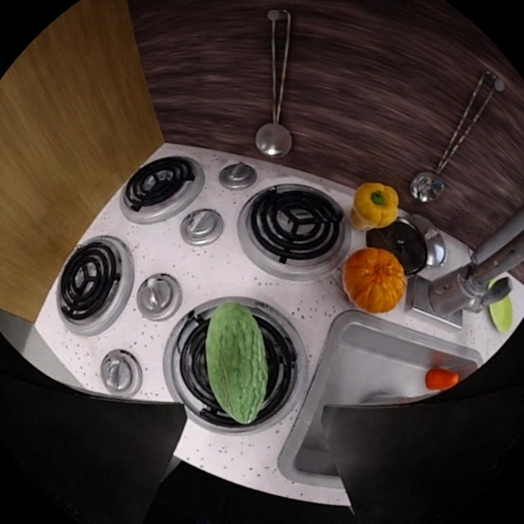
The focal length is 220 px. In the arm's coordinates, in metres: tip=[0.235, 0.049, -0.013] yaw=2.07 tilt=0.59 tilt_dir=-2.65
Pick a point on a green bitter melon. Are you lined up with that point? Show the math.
Green bitter melon: pixel (228, 328)
Going straight down, the gripper lands at: (255, 399)
Gap right in the image ≈ -0.017 m
Gap up in the image ≈ 0.048 m
Image right, in the arm's axes = (cos(yaw), sin(yaw)) = (cos(2.07), sin(2.07)) = (-0.479, 0.878)
Image up, in the arm's axes = (-sin(yaw), cos(yaw)) = (-0.878, -0.479)
Move = gap right × image right + gap up × image up = -0.017 × (-0.479, 0.878) + 0.048 × (-0.878, -0.479) = (-0.034, -0.038) m
New position = tip + move = (0.235, 0.049) + (-0.034, -0.038) = (0.201, 0.011) m
Distance to move = √((-0.034)² + (-0.038)²) = 0.051 m
Lined up (within 0.02 m)? 0.051 ≥ 0.02, so no
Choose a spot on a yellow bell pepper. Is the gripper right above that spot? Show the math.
Yellow bell pepper: pixel (378, 200)
Going straight down, the gripper lands at: (255, 399)
Gap right in the image ≈ 0.116 m
Gap up in the image ≈ 0.161 m
Image right, in the arm's axes = (cos(yaw), sin(yaw)) = (cos(2.07), sin(2.07)) = (-0.479, 0.878)
Image up, in the arm's axes = (-sin(yaw), cos(yaw)) = (-0.878, -0.479)
Move = gap right × image right + gap up × image up = 0.116 × (-0.479, 0.878) + 0.161 × (-0.878, -0.479) = (-0.197, 0.025) m
New position = tip + move = (0.235, 0.049) + (-0.197, 0.025) = (0.038, 0.074) m
Distance to move = √((-0.197)² + 0.025²) = 0.199 m
Lined up (within 0.02 m)? 0.199 ≥ 0.02, so no
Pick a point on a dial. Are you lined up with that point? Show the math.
Dial: pixel (114, 375)
Going straight down, the gripper lands at: (255, 399)
Gap right in the image ≈ -0.134 m
Gap up in the image ≈ -0.002 m
Image right, in the arm's axes = (cos(yaw), sin(yaw)) = (cos(2.07), sin(2.07)) = (-0.479, 0.878)
Image up, in the arm's axes = (-sin(yaw), cos(yaw)) = (-0.878, -0.479)
Move = gap right × image right + gap up × image up = -0.134 × (-0.479, 0.878) + (-0.002) × (-0.878, -0.479) = (0.066, -0.117) m
New position = tip + move = (0.235, 0.049) + (0.066, -0.117) = (0.301, -0.068) m
Distance to move = √(0.066² + (-0.117)²) = 0.134 m
Lined up (within 0.02 m)? 0.134 ≥ 0.02, so no
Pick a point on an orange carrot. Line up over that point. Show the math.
Orange carrot: pixel (442, 376)
Going straight down, the gripper lands at: (255, 399)
Gap right in the image ≈ 0.243 m
Gap up in the image ≈ -0.023 m, ignoring height (the point only appears above the landing spot because of the viewpoint)
Image right, in the arm's axes = (cos(yaw), sin(yaw)) = (cos(2.07), sin(2.07)) = (-0.479, 0.878)
Image up, in the arm's axes = (-sin(yaw), cos(yaw)) = (-0.878, -0.479)
Move = gap right × image right + gap up × image up = 0.243 × (-0.479, 0.878) + (-0.023) × (-0.878, -0.479) = (-0.096, 0.224) m
New position = tip + move = (0.235, 0.049) + (-0.096, 0.224) = (0.139, 0.273) m
Distance to move = √((-0.096)² + 0.224²) = 0.244 m
Lined up before the move (within 0.02 m)? 0.244 ≥ 0.02, so no
